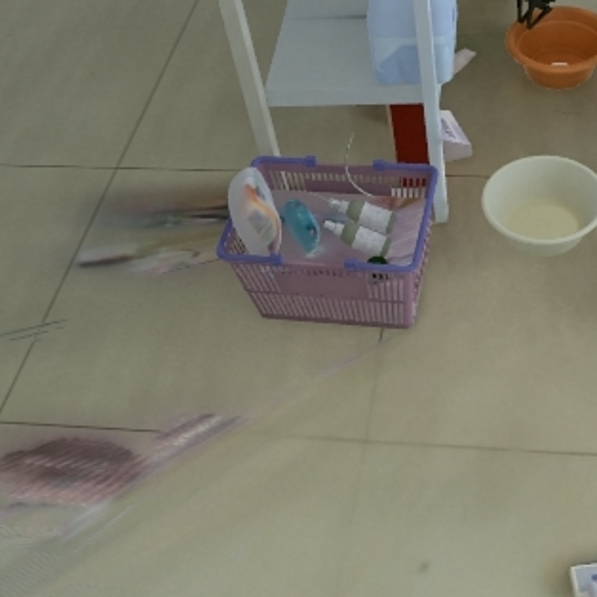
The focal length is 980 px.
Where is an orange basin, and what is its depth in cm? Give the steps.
Location: (561, 52)
Edge pixels: (526, 74), (590, 11)
Apparent size = sqrt((590 - 526)**2 + (74 - 11)**2) = 90 px
Actual size ~ 26.3 cm
Depth = focal length * actual size / apparent size = 980 * 26.3 / 90 = 286.4 cm
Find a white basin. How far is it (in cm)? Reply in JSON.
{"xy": [514, 202], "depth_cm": 241.6}
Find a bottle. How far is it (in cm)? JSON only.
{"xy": [367, 219], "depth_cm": 216.5}
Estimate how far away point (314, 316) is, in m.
2.23
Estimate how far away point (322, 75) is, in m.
2.22
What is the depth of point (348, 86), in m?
2.18
